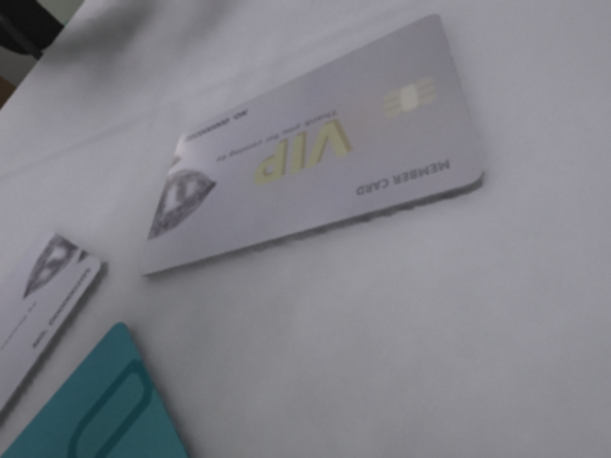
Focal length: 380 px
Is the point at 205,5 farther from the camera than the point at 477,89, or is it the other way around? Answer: The point at 205,5
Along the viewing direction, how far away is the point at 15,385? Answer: Approx. 0.103 m
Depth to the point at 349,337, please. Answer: Approx. 0.064 m
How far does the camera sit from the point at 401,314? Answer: Approx. 0.061 m
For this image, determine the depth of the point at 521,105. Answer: Approx. 0.070 m
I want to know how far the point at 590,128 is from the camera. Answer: Approx. 0.061 m
